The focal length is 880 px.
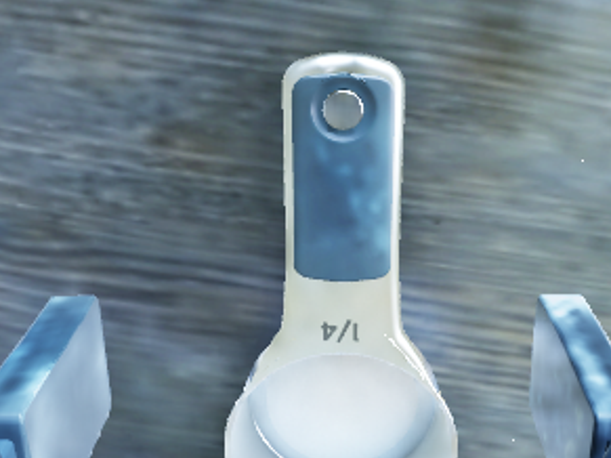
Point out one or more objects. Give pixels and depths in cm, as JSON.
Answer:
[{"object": "small metal measuring cup", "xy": [355, 440], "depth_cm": 24.8}]

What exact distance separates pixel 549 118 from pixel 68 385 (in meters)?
0.138

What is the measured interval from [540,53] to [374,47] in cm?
4.0

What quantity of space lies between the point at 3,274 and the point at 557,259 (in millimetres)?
146

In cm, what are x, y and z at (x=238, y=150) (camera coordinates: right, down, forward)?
(-1.7, -1.9, 22.1)

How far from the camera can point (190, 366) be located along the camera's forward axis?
244 mm

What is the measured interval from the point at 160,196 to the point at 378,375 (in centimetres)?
7.6

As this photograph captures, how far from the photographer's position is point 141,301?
23.7 cm

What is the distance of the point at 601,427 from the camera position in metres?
0.104

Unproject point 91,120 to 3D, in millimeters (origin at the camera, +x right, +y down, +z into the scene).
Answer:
(-52, -26, 220)

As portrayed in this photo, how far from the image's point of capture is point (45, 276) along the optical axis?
236 mm

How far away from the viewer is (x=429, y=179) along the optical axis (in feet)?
0.726

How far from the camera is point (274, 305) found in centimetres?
23.6

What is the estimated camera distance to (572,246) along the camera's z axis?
22.5 cm

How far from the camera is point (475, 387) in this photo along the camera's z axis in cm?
24.2
